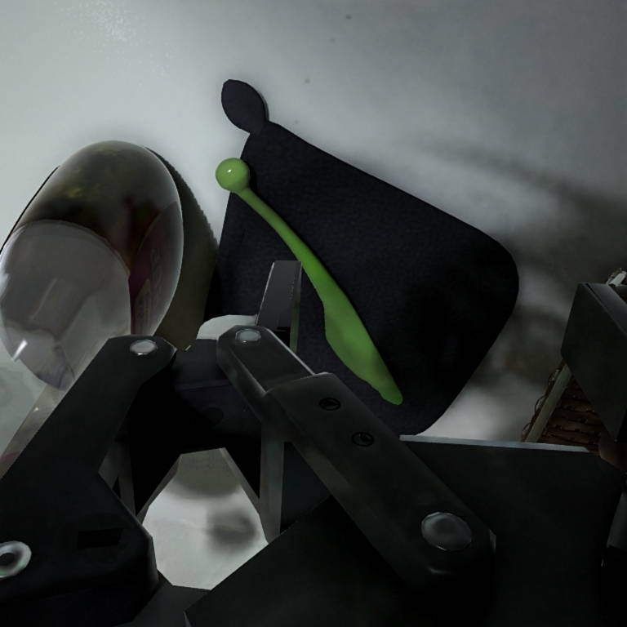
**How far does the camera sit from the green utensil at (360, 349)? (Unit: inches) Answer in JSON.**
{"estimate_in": 13}

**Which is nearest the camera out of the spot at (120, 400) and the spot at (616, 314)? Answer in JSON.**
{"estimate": "spot at (120, 400)"}

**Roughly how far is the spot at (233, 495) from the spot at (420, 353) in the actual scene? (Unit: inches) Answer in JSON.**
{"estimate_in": 7}

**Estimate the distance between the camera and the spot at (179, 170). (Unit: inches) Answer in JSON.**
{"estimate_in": 12}

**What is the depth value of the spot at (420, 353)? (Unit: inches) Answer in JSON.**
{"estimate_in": 13}

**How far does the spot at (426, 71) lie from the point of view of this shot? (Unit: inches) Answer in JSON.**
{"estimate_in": 11}

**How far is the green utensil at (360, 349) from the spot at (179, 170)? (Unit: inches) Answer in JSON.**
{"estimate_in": 5}

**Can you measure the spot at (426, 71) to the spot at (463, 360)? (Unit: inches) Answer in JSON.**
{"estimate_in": 6}

